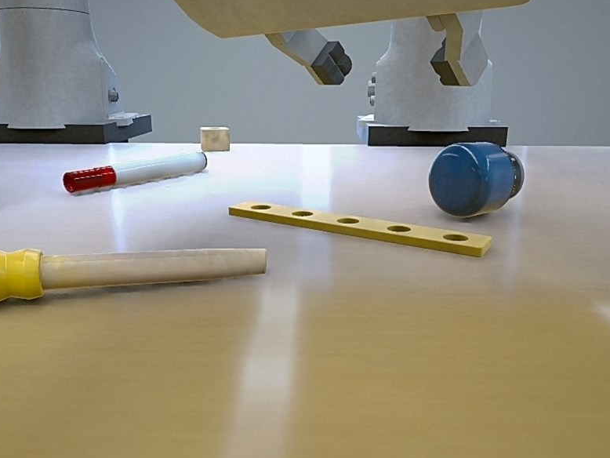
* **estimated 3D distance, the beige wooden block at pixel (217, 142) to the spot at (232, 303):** 0.45 m
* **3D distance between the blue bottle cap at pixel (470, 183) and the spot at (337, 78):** 0.09 m
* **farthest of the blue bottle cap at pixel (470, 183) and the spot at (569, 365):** The blue bottle cap at pixel (470, 183)
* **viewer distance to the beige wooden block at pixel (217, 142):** 0.62 m
